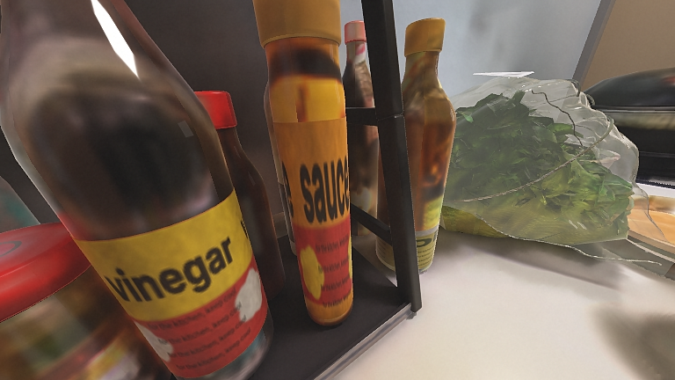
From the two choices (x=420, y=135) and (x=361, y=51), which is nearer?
(x=420, y=135)

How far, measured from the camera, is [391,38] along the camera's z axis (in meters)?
0.151

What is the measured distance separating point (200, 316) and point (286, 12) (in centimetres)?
16.7

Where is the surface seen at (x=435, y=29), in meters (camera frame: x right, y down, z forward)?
(0.084, -0.137, 0.170)

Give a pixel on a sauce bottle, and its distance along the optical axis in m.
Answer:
[305,139], 0.116 m

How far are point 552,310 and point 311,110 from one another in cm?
30.6

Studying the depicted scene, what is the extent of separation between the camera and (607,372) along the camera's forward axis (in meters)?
0.159

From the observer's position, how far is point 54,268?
96 mm

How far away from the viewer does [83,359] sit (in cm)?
10.7

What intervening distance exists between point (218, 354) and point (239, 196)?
4.25 inches

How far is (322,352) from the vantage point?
171mm

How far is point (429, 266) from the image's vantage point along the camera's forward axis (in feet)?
0.856

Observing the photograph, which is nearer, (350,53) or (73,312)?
(73,312)

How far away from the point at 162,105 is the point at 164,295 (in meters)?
0.094

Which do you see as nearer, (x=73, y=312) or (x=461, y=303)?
(x=73, y=312)

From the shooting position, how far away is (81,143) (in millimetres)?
72

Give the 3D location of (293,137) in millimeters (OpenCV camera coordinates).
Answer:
(-26, -31, 117)

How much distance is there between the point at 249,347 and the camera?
0.483 ft
